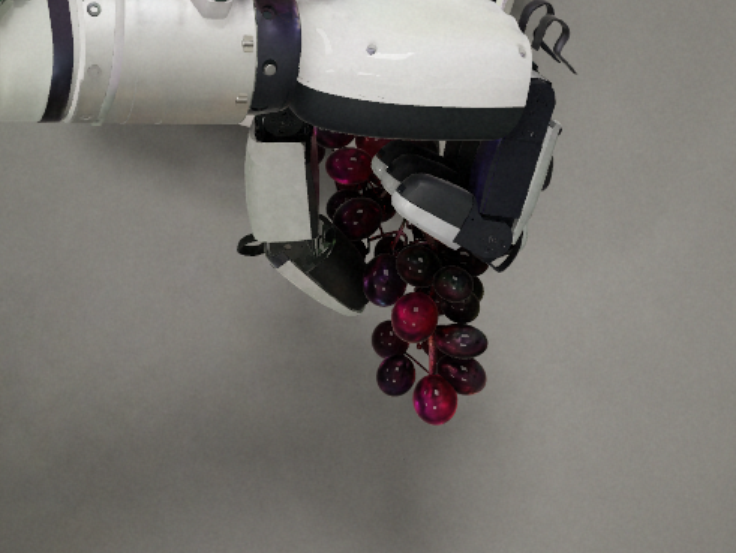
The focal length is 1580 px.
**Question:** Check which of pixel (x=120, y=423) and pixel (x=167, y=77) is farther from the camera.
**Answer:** The farther one is pixel (x=120, y=423).

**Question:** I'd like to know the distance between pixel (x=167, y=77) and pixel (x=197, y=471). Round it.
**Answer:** Straight line: 30 centimetres.

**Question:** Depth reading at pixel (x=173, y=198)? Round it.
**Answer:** About 86 centimetres from the camera.

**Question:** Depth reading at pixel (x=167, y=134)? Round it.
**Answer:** 88 centimetres.

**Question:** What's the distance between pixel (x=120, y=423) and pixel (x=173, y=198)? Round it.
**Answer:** Best guess: 13 centimetres.

